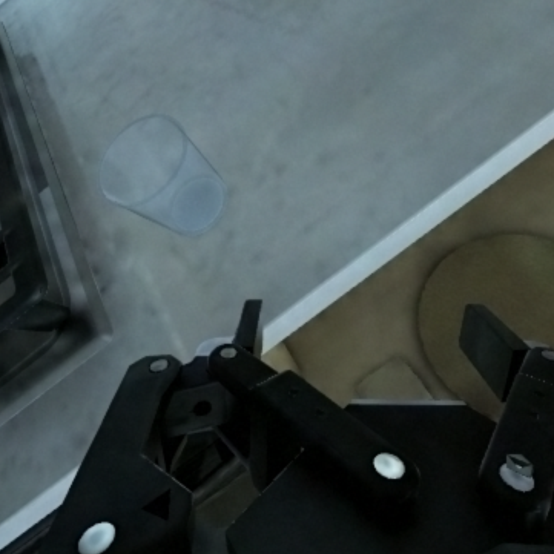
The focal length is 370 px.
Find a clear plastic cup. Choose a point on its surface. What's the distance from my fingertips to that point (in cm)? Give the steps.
Where the fingertips would meet: at (362, 307), depth ~ 17.2 cm
Clear plastic cup: at (141, 158), depth ~ 27.3 cm
Ahead = object depth - fingertip depth = 27.3 - 17.2 = 10.1 cm
Right of the fingertips ~ -14.7 cm
Down from the fingertips ~ -9.6 cm
Straight-line distance = sqrt(ahead**2 + right**2 + down**2) = sqrt(10.1**2 + (-14.7)**2 + (-9.6)**2) = 20.3 cm
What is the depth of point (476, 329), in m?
0.149
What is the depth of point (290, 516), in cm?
6.8
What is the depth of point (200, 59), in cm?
35.2
